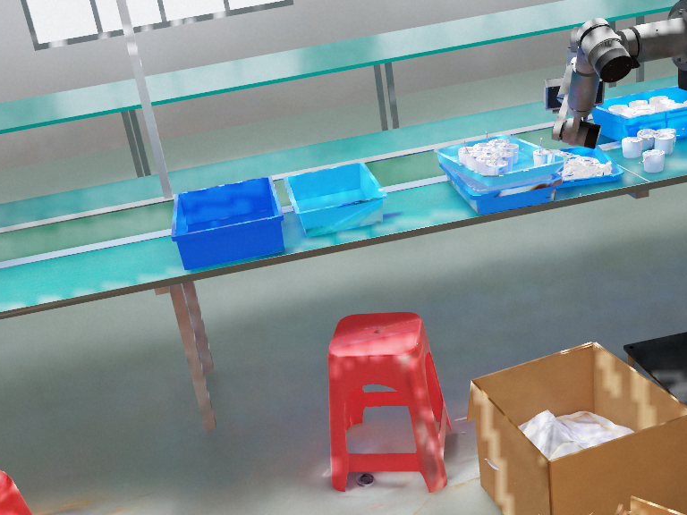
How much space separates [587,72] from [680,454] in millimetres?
941

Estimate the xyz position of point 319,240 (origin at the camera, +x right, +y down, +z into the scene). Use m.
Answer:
(-0.068, -0.047, 2.253)

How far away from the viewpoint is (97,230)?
2.648 m

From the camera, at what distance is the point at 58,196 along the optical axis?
3.111 m

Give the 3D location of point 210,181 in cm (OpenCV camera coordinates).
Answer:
(-50.3, -29.0, 298.7)

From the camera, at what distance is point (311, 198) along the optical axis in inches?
101.92

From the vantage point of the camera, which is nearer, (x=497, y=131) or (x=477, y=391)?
(x=477, y=391)

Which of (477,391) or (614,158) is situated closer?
(477,391)

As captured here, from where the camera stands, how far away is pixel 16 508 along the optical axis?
191.3 cm

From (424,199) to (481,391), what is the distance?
63.4 centimetres

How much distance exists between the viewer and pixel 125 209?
2814mm

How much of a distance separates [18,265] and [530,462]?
63.50 inches

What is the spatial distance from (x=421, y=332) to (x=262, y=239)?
0.546 metres

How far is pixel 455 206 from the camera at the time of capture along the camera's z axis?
2352mm

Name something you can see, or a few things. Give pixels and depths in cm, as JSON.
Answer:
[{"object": "light blue bin", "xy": [361, 204], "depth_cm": 226.9}, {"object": "red stool", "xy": [403, 347], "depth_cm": 222.4}, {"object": "blue tray", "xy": [489, 204], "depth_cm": 224.1}, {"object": "dark blue bin", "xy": [246, 213], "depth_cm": 254.3}]

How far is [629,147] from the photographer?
2501 mm

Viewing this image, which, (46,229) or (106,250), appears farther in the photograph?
(46,229)

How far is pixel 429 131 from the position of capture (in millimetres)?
3170
